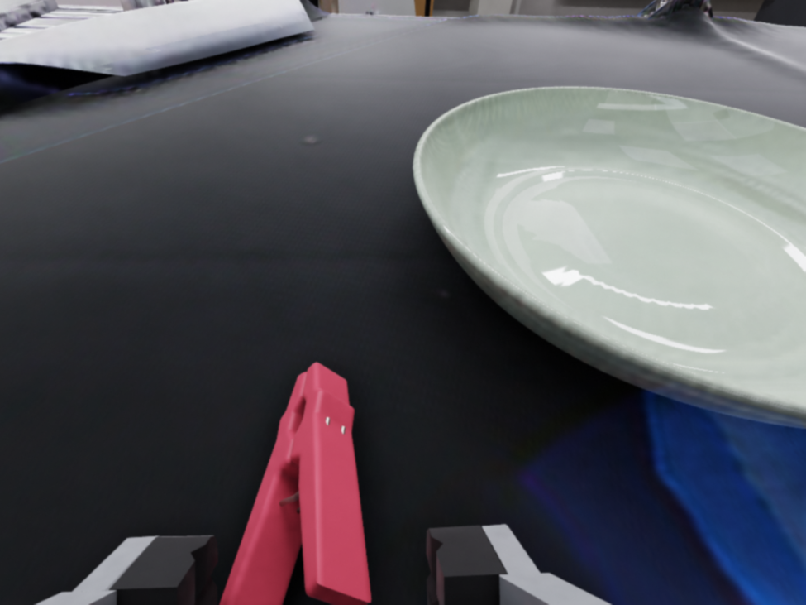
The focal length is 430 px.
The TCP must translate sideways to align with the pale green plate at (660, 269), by 122 millimeters to the right.
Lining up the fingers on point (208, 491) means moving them 29 millimeters to the left and 5 millimeters up.
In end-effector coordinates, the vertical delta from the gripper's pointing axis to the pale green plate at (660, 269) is 63 millimeters up.
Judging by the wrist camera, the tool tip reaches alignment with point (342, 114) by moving up.
